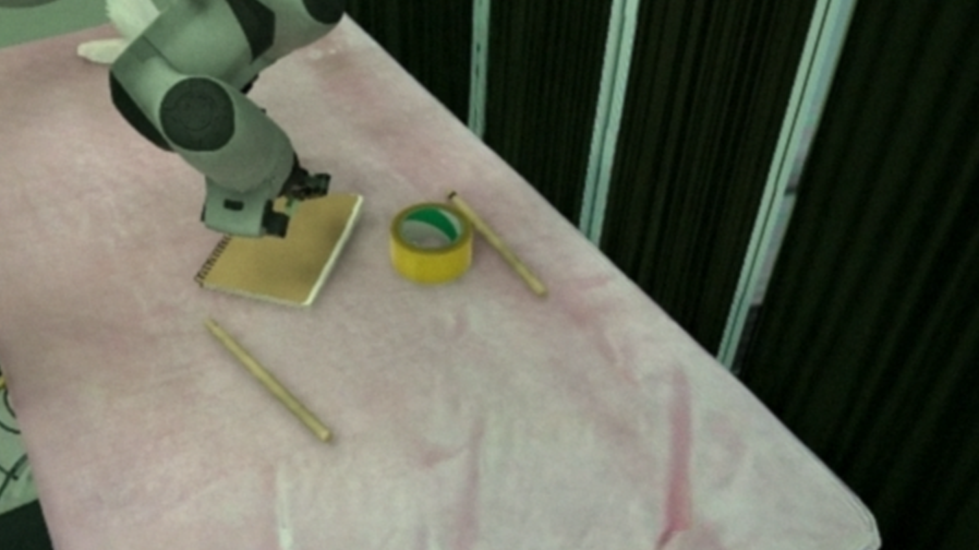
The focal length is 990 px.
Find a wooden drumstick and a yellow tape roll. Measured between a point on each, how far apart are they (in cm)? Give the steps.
Wooden drumstick: at (239, 351), depth ~ 112.0 cm
Yellow tape roll: at (420, 263), depth ~ 121.1 cm
Difference in the image plane ~ 22.5 cm
Depth difference = 121.1 - 112.0 = 9.1 cm
Total distance = sqrt(difference in the image plane**2 + depth difference**2) = sqrt(22.5**2 + 9.1**2) = 24.3 cm
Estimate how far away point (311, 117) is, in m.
1.517
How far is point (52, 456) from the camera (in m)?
1.022
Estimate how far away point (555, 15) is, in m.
1.831
